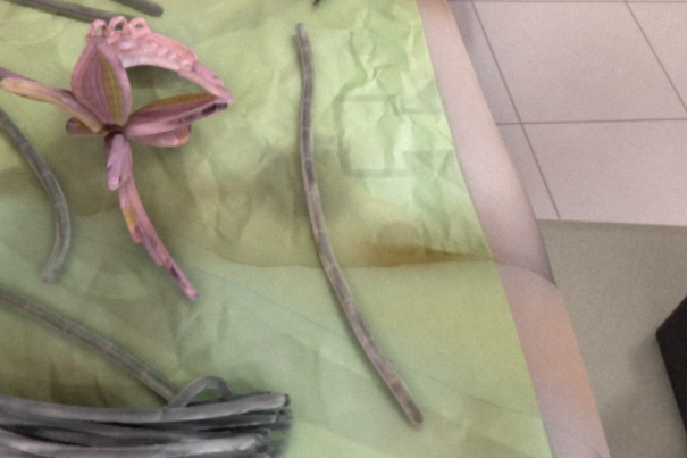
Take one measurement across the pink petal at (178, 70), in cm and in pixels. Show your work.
Real size ≈ 10.2 cm
Endpoints: (96, 20), (231, 103)
Size in pixels = √((231 - 96)² + (103 - 20)²) = 158 px
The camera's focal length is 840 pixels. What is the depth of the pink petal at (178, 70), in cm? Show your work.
Depth = focal length · real size / size in pixels = 840 · 10.2 / 158 = 54.2 cm
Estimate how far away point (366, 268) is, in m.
0.50
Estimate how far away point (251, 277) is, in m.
0.48
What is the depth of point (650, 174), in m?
1.27
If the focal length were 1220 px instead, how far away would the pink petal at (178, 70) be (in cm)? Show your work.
Depth = focal length · real size / size in pixels = 1220 · 10.2 / 158 = 78.8 cm
